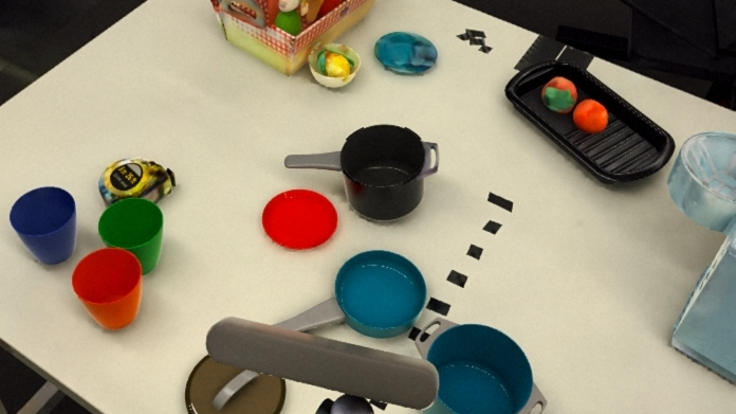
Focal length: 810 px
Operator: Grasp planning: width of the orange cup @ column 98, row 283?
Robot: Best guess: 76 millimetres.
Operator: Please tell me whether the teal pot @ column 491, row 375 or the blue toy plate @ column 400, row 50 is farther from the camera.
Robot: I think the blue toy plate.
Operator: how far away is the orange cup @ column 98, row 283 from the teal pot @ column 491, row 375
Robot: 476 millimetres
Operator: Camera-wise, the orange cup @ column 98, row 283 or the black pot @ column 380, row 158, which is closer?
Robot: That's the orange cup.
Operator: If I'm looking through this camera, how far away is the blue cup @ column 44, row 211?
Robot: Around 1041 millimetres.
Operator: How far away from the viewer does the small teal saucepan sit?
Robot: About 1010 millimetres from the camera.
